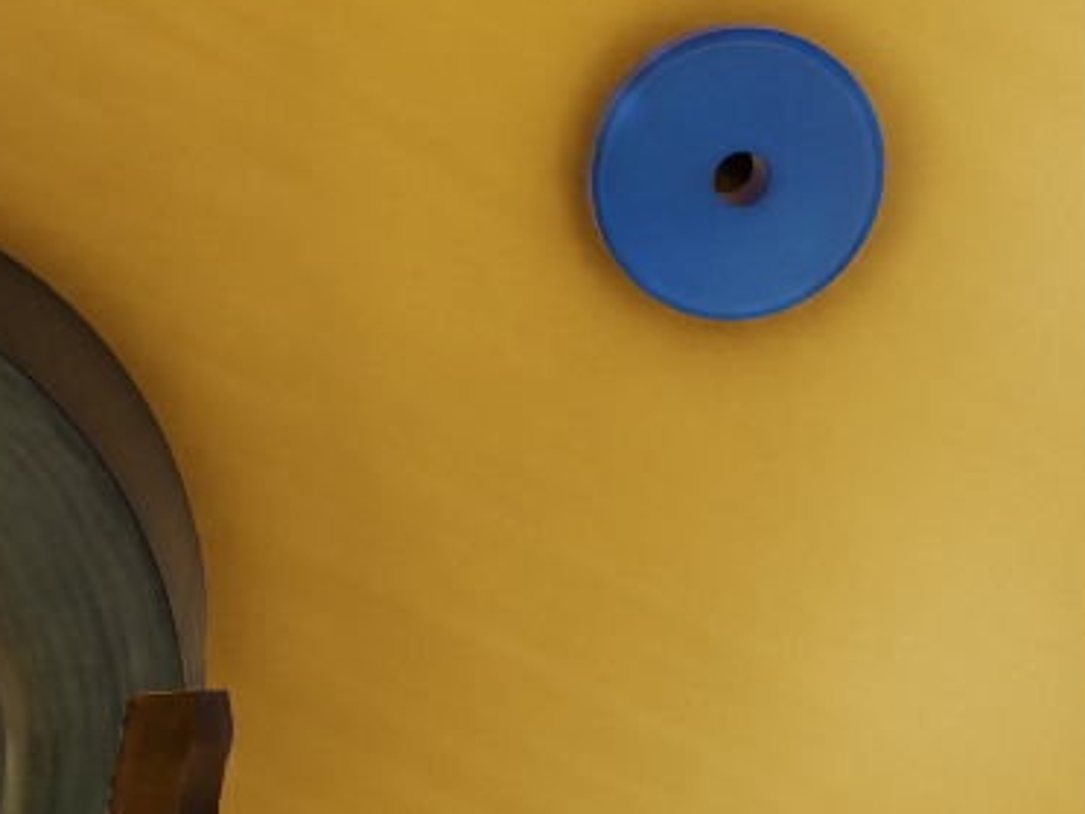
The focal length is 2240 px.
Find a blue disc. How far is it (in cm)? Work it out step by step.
Pixel: (832, 202)
Edge pixels: (586, 172), (883, 172)
Size in the image = 883 − 586 = 297 px
Actual size ≈ 3.7 cm
Depth = focal length × actual size ÷ size in the image = 2240 × 3.7 ÷ 297 = 27.9 cm
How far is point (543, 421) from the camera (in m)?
0.302
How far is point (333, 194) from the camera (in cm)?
29.1
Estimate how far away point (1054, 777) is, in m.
0.321
